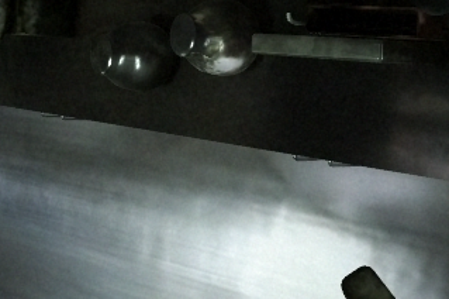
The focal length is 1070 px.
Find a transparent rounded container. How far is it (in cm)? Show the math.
Position in the image: (140, 51)
Endpoints: (90, 56), (172, 56)
Size in pixels = 172 − 90 = 82 px
Actual size ≈ 14.2 cm
Distance = focal length × actual size ÷ size in pixels = 1070 × 14.2 ÷ 82 = 185.3 cm
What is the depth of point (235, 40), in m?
1.690
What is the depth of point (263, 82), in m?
1.734
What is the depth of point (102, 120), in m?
2.072
